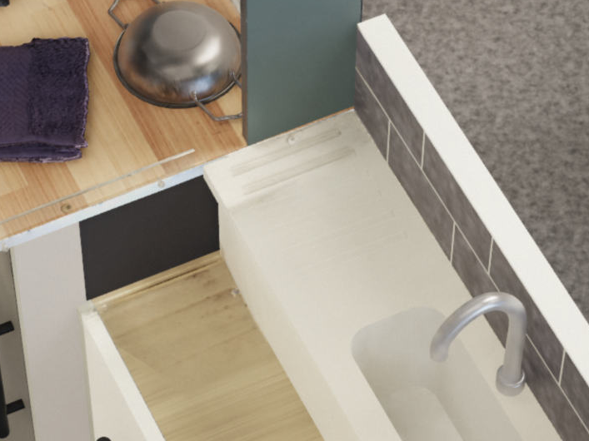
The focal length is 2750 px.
distance camera the purple rag at pixel x=37, y=81
Measure in centimeters. Tell me briefly.
The purple rag at pixel x=37, y=81 lies at roughly 200cm from the camera.
distance camera pixel x=391, y=376
Measure in centimeters. Tell me briefly.
Pixel x=391, y=376 lies at roughly 195cm from the camera.
distance camera the silver metal wok at pixel x=181, y=68
Measure in centimeters. Tell me briefly.
The silver metal wok at pixel x=181, y=68 lies at roughly 199cm from the camera.
distance camera pixel x=123, y=74
Measure in centimeters. Tell me briefly.
Pixel x=123, y=74 lies at roughly 201cm from the camera.
distance camera pixel x=6, y=320
Measure in centimeters. Tell me briefly.
Pixel x=6, y=320 lies at roughly 209cm from the camera.
